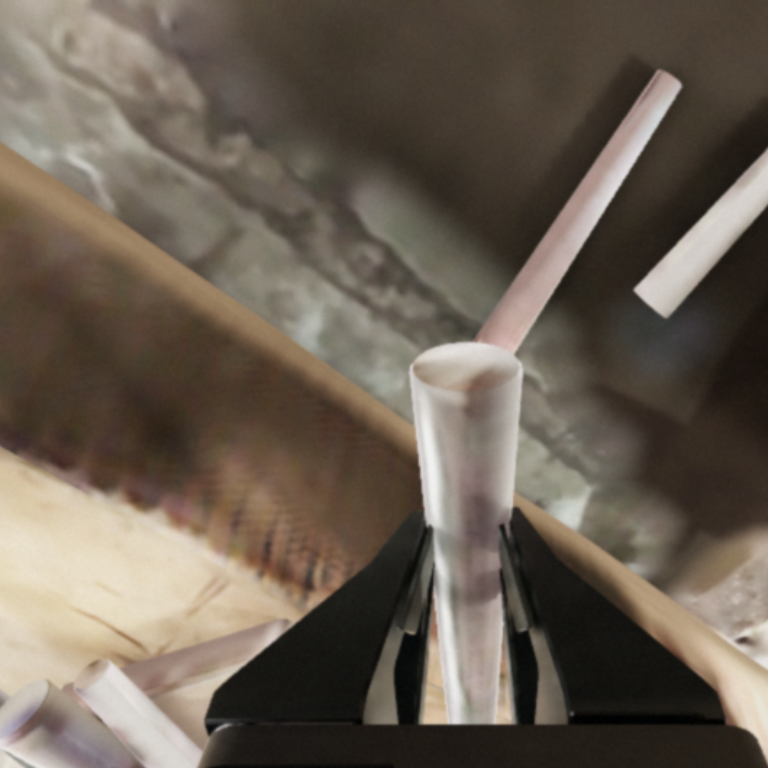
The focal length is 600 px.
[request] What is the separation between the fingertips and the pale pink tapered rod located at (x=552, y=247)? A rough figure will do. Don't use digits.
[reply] Nineteen centimetres
